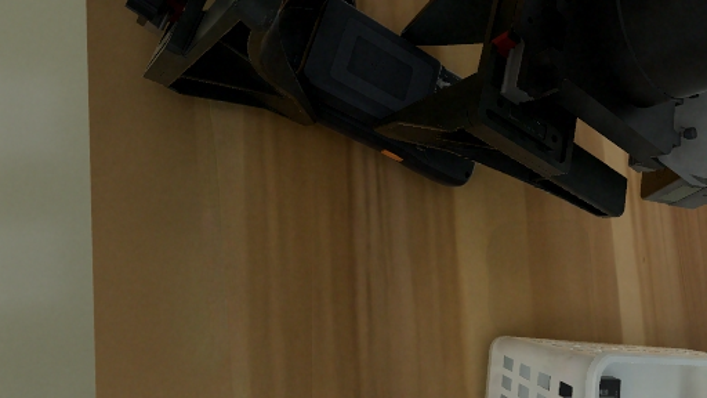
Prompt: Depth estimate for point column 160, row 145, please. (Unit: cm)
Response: Roughly 19.1 centimetres from the viewpoint.

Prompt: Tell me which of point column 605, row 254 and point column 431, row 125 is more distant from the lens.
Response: Point column 605, row 254, it's more distant.

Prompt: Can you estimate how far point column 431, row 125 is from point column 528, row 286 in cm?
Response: approx 19.7 centimetres

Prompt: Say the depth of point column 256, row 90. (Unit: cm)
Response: Approximately 17.4 centimetres.

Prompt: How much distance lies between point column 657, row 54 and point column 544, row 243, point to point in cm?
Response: 20.4 centimetres or so.

